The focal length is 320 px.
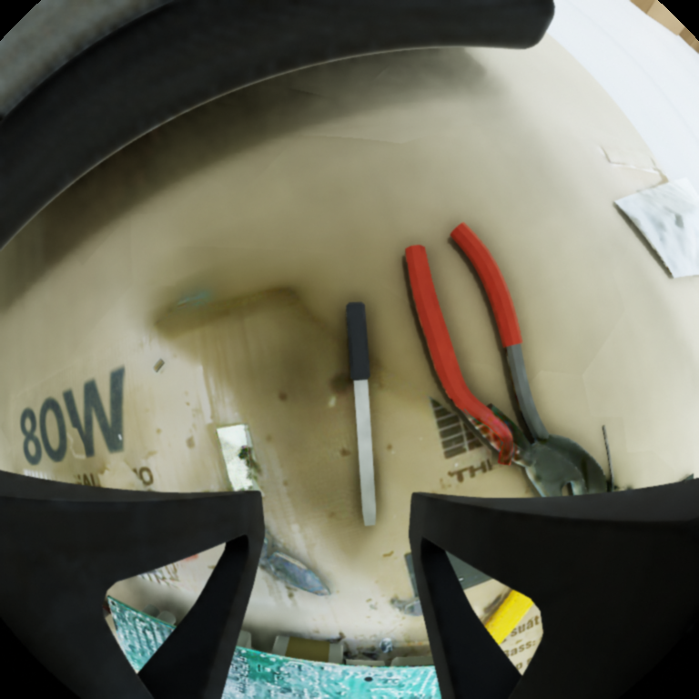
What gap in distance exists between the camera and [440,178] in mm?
172

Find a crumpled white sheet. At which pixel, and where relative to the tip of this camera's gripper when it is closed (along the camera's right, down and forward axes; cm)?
(673, 222), offset (26.6, -14.7, 7.1)

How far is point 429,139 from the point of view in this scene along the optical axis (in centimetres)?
17.6

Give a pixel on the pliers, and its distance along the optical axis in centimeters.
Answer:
(550, 455), 14.0 centimeters

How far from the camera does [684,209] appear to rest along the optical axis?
0.143 meters

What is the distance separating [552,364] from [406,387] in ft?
0.290

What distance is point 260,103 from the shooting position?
0.587ft

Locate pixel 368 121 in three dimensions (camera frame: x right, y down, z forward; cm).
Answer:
(1.2, -15.2, 17.7)

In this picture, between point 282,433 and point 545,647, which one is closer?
point 545,647

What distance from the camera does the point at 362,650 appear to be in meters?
0.136

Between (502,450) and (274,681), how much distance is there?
181mm

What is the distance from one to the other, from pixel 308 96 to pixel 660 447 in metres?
0.368

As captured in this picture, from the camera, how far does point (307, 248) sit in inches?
6.48

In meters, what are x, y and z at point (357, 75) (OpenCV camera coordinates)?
(0.006, -0.211, 0.184)

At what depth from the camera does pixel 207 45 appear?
0.297 ft

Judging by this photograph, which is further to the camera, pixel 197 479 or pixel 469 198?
pixel 469 198

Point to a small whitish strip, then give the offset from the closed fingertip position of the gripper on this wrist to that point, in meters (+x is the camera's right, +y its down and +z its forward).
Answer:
(237,442), offset (-0.053, 0.002, 0.072)

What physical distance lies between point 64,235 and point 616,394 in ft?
1.344

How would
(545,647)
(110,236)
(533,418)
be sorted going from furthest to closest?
1. (110,236)
2. (533,418)
3. (545,647)

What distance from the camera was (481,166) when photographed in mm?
174
